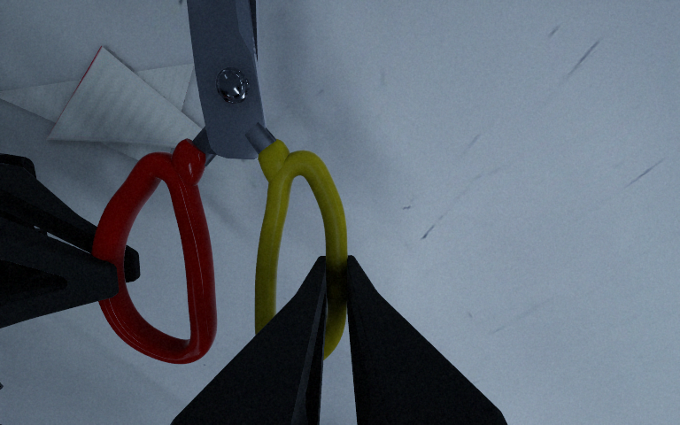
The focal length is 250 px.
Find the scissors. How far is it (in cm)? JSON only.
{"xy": [222, 68], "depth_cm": 8.3}
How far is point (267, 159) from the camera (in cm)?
9.0
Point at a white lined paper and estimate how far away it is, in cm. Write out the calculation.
Position in the image: (51, 110)
Opposite edges: (40, 86), (44, 117)
Span in pixels = √((44 - 40)² + (117 - 86)²) = 31 px
Actual span ≈ 2.2 cm
Depth = focal length × actual span / span in pixels = 250 × 2.2 / 31 = 17.7 cm
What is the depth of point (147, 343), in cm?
11.5
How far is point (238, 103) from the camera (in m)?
0.086
